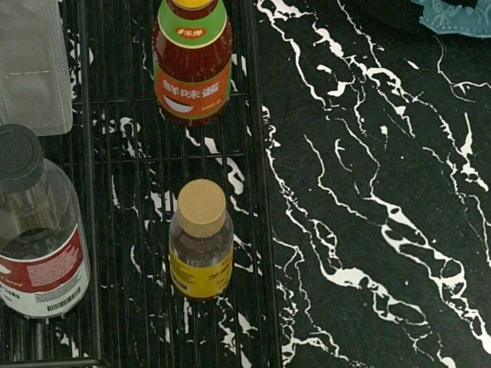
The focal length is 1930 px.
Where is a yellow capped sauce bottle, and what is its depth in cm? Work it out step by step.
Position in the image: (202, 30)
Edge pixels: (153, 62), (231, 62)
Apparent size = 231 − 153 = 78 px
Physical size ≈ 5.1 cm
Depth = focal length × physical size / apparent size = 1930 × 5.1 / 78 = 126.2 cm
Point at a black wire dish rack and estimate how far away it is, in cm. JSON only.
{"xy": [263, 209], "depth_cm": 128.6}
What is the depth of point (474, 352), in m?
1.431
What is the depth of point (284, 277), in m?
1.446
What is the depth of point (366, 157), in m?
1.480
